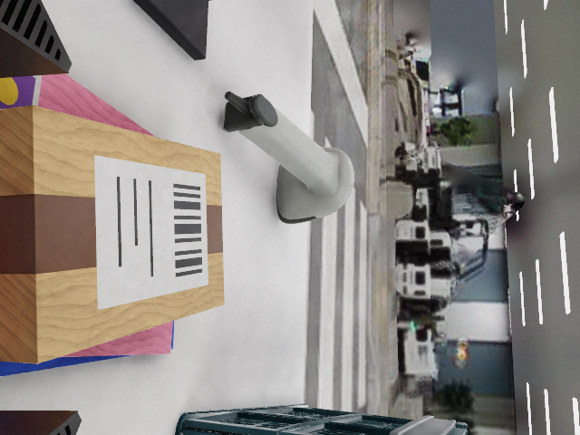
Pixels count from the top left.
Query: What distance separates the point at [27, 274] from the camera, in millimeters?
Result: About 179 mm.
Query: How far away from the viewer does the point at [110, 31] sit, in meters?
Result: 0.285 m from the camera.
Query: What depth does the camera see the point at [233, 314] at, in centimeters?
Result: About 43.1 cm.
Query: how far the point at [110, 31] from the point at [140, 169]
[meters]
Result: 0.096 m
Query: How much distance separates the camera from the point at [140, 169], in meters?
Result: Roughly 0.234 m.
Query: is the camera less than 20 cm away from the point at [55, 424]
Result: Yes.
